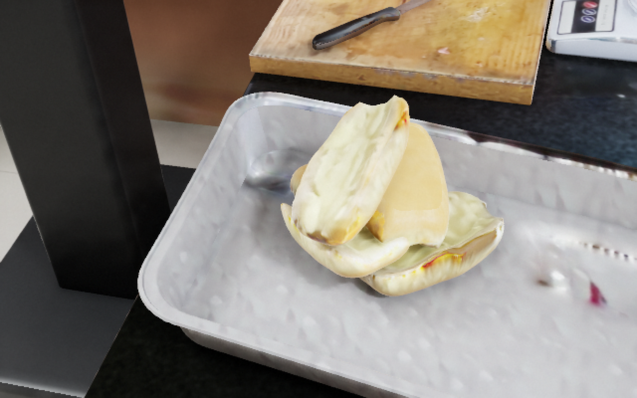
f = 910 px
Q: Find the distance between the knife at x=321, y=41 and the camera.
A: 90.6 centimetres
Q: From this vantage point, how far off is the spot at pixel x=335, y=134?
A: 70.0 centimetres
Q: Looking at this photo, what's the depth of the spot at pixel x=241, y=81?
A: 233.7 centimetres
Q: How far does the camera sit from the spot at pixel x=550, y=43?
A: 92.1 centimetres
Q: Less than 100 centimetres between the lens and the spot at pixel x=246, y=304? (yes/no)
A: yes
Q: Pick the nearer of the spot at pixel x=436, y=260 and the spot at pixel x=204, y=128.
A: the spot at pixel x=436, y=260
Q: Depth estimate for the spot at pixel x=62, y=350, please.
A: 151.2 centimetres
